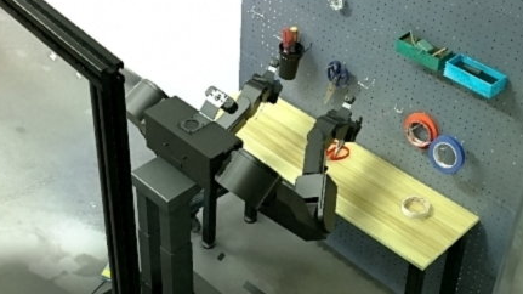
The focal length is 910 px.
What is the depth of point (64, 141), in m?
4.05
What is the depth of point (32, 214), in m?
3.69
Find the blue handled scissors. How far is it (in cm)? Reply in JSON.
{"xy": [330, 89], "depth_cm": 296.2}
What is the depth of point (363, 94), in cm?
291.3
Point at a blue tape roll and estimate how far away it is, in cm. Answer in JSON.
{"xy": [433, 143], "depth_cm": 268.8}
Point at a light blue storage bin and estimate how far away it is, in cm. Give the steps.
Position in the image: (455, 67)
Edge pixels: (447, 62), (502, 89)
Apparent span = √((502 − 447)² + (89 − 62)²) = 61 px
Physical span ≈ 16.7 cm
Depth = focal length × physical span / apparent span = 910 × 16.7 / 61 = 249.1 cm
